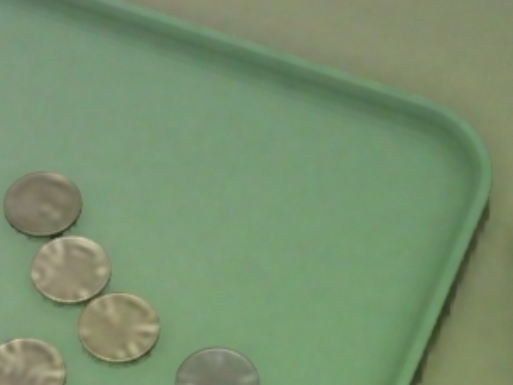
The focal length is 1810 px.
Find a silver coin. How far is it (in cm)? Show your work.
Pixel: (232, 384)
Opposite edges: (174, 384), (259, 384)
Span in the image = 259 − 174 = 85 px
True span ≈ 2.4 cm
Depth = focal length × true span / span in the image = 1810 × 2.4 / 85 = 51.1 cm
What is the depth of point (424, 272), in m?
0.53
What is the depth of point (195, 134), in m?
0.56
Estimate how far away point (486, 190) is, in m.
0.54
